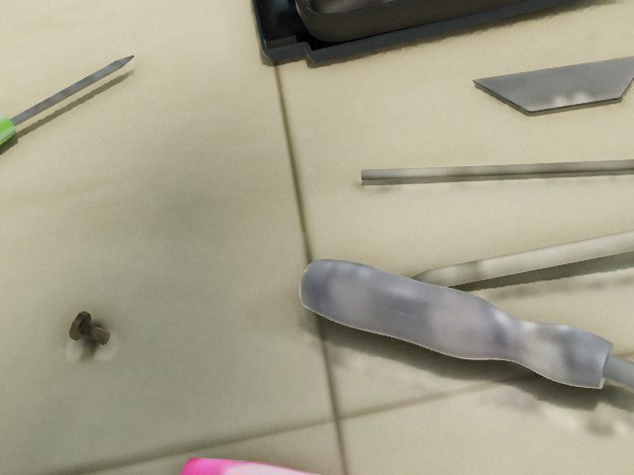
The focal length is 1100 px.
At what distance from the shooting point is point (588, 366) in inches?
10.70

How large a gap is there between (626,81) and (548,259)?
0.081 metres

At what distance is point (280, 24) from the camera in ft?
1.262

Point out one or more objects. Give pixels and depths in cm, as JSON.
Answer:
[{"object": "grey handled screwdriver", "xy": [566, 348], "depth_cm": 27.3}, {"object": "loose dark screw", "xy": [92, 332], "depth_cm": 31.7}, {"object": "thin metal rod", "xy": [373, 174], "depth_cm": 34.0}, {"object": "knife blade", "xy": [557, 84], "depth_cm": 35.4}]

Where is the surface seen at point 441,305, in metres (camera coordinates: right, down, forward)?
(0.033, 0.018, 0.286)

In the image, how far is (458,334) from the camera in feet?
0.930

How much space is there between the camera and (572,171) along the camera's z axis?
33.0cm

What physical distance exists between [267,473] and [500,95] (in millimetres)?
152

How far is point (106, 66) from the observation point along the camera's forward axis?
389 millimetres

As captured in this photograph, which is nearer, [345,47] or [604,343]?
[604,343]

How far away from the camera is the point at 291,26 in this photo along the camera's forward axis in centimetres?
38.3

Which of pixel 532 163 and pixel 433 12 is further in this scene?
pixel 433 12

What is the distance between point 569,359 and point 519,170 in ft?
0.256

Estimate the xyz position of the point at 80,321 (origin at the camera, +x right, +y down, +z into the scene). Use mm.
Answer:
(-68, 24, 316)

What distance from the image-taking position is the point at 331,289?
29.7 cm

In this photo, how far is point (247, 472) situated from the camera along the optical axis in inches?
10.77

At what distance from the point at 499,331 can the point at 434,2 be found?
5.31 inches

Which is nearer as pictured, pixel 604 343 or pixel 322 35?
pixel 604 343
